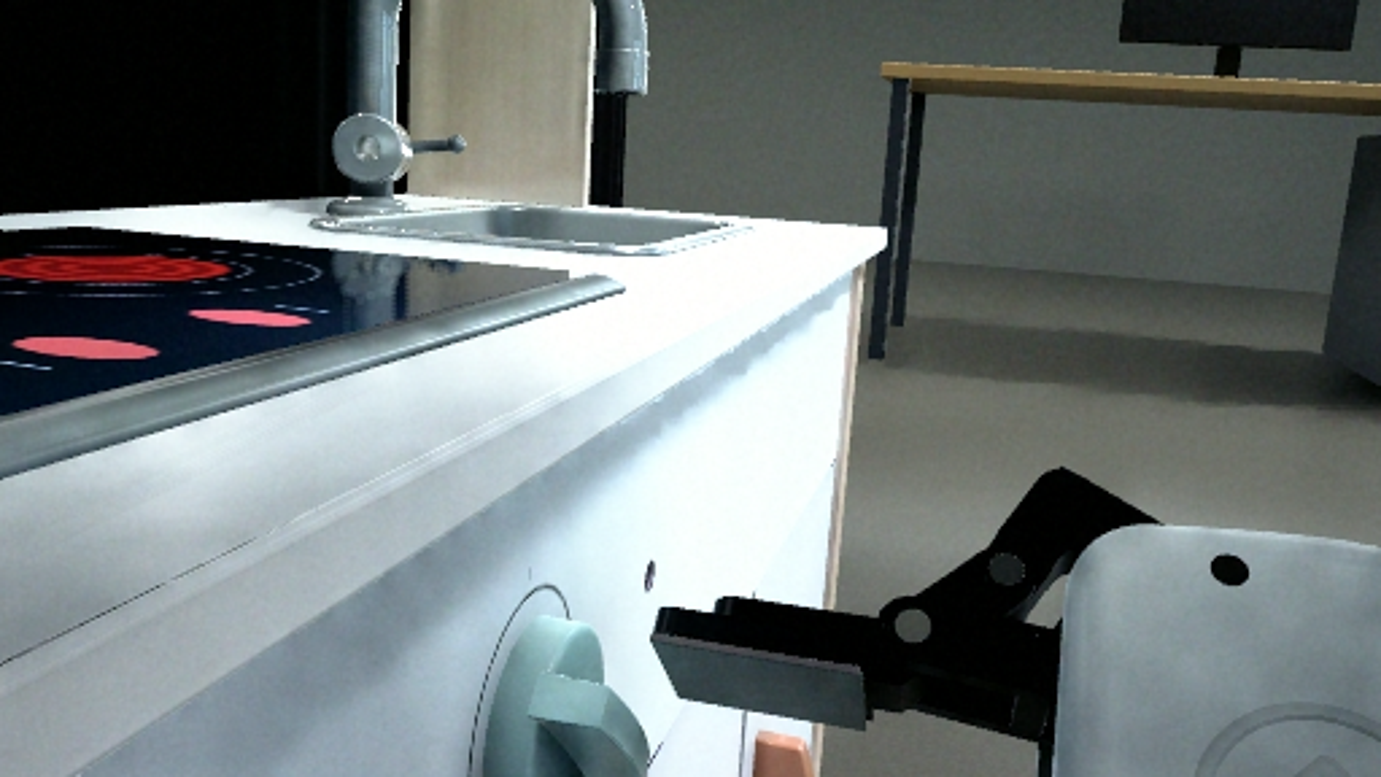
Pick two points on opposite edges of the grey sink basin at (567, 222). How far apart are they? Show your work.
Actual span ≈ 14.6 cm
Edge pixels: (361, 214), (717, 242)
Span in pixels = √((717 − 361)² + (242 − 214)²) = 357 px
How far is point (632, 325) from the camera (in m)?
0.266
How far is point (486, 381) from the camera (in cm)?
19.7
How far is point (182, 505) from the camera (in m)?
0.125
